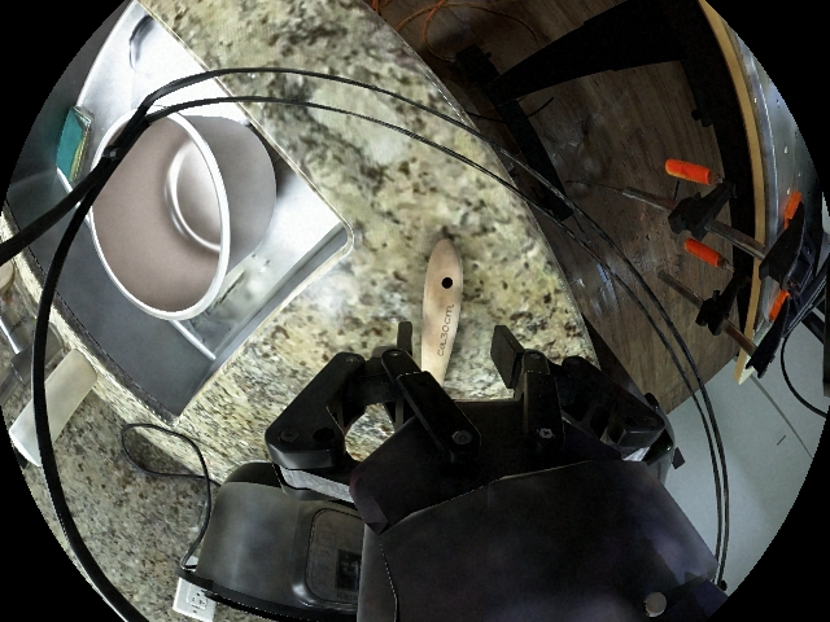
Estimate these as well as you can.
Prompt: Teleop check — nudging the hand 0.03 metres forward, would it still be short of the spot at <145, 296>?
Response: yes

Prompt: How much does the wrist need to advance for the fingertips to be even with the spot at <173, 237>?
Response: 0.15 metres

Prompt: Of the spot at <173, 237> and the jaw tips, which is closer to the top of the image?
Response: the spot at <173, 237>

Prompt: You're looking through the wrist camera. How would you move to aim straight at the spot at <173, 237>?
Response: left by 0.33 metres / up by 0.06 metres

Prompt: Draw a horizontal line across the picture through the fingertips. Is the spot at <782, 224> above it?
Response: yes

